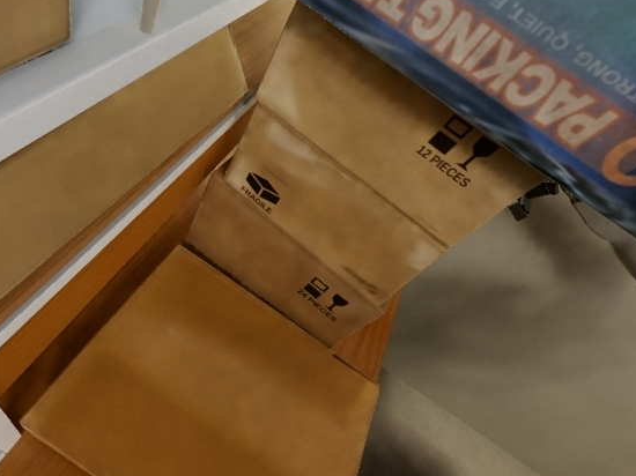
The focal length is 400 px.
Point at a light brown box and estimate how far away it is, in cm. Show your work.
Location: (334, 202)
Edge pixels: (238, 143), (413, 277)
Apparent size = sqrt((413 - 238)**2 + (277 - 143)**2) = 220 px
True size ~ 30.0 cm
Distance = focal length * true size / apparent size = 400 * 30.0 / 220 = 54.5 cm
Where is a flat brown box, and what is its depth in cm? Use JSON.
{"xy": [251, 453], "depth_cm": 56.9}
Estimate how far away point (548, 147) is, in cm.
31.7
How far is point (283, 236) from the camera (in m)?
0.619
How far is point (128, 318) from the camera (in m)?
0.613
